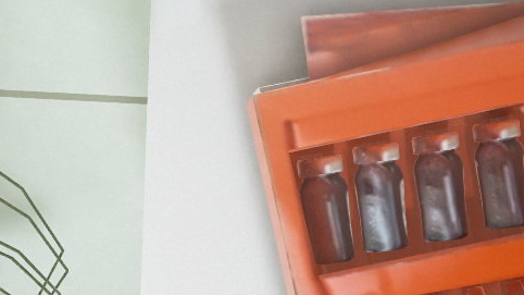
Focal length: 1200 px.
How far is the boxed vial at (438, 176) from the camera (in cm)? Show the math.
Actual size ≈ 5.0 cm
Edge pixels: (433, 133), (447, 240)
Apparent size = √((447 - 433)² + (240 - 133)²) = 108 px
Depth = focal length · actual size / apparent size = 1200 · 5.0 / 108 = 55.6 cm
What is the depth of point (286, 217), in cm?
54.9
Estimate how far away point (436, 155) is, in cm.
55.7
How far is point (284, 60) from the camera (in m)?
0.619
